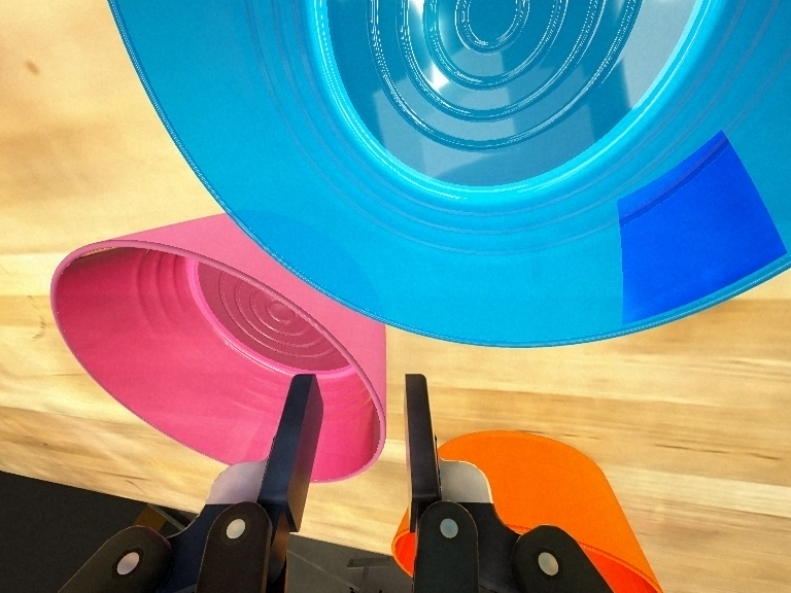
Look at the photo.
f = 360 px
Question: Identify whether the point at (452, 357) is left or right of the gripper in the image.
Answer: Right

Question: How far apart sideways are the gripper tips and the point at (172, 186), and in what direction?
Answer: 2.9 in to the left

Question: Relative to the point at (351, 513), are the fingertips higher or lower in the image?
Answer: Higher

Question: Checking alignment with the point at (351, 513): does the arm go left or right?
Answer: Left

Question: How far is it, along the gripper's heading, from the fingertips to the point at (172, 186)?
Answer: 2.4 in

